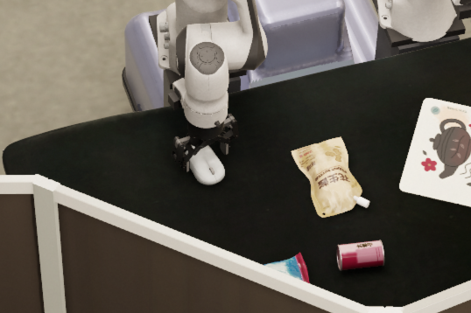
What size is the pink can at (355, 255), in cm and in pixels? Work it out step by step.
Physical size ≈ 9.7 cm
Edge pixels: (337, 258), (384, 252)
Apparent size = √((384 − 337)² + (258 − 252)²) = 47 px
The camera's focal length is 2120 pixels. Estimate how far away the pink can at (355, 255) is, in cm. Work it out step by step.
Depth = focal length × physical size ÷ apparent size = 2120 × 9.7 ÷ 47 = 437.5 cm
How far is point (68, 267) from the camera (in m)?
3.273
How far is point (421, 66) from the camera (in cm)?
463.0
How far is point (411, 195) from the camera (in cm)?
440.9
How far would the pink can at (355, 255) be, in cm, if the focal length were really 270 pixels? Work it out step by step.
Depth = focal length × physical size ÷ apparent size = 270 × 9.7 ÷ 47 = 55.7 cm
